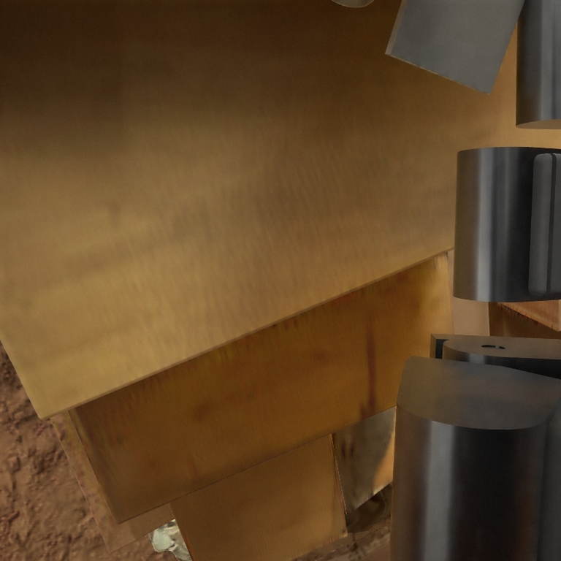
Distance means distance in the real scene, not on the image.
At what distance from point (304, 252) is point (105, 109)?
68mm

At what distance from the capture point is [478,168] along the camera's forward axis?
8.9 cm

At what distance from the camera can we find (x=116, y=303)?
0.164 m

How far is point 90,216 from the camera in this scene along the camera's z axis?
0.505 ft

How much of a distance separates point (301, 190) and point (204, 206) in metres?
0.029

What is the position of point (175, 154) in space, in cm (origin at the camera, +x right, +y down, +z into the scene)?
(-2.7, -3.3, 15.7)

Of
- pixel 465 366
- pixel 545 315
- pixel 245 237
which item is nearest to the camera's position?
pixel 465 366

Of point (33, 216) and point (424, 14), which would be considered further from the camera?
point (33, 216)

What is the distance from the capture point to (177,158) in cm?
15.8

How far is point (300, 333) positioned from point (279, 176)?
109mm

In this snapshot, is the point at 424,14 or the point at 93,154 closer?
the point at 424,14

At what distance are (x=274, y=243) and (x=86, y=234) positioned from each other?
2.04 inches

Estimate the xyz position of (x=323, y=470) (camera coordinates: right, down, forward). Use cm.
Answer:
(2.8, 12.5, 39.6)

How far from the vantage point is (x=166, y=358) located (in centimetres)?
17.3

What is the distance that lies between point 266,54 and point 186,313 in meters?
0.074

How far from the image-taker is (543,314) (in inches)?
25.45

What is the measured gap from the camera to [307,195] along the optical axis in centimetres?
17.4

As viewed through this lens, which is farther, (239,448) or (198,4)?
(239,448)

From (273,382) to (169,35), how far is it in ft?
0.527

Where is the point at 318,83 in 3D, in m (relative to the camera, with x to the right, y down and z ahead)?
(0.010, -0.054, 0.166)

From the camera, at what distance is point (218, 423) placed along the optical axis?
26.1 centimetres

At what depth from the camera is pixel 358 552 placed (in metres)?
1.498

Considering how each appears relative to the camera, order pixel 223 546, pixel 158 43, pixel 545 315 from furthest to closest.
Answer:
pixel 545 315 → pixel 223 546 → pixel 158 43
